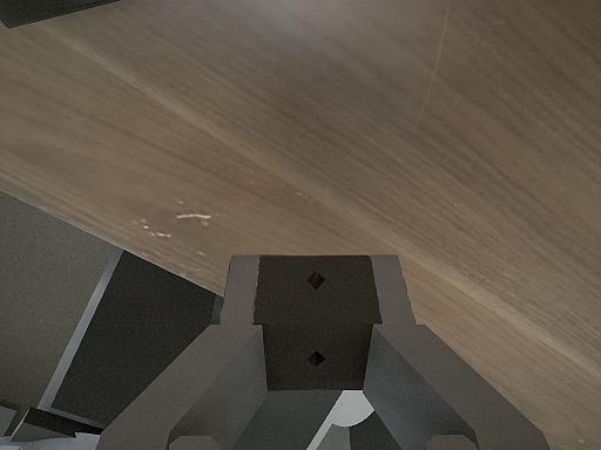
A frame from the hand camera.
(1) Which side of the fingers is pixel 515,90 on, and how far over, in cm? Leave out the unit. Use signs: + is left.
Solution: -10.7
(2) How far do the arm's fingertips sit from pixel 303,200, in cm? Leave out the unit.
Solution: 19.0
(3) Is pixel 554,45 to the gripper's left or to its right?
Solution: right
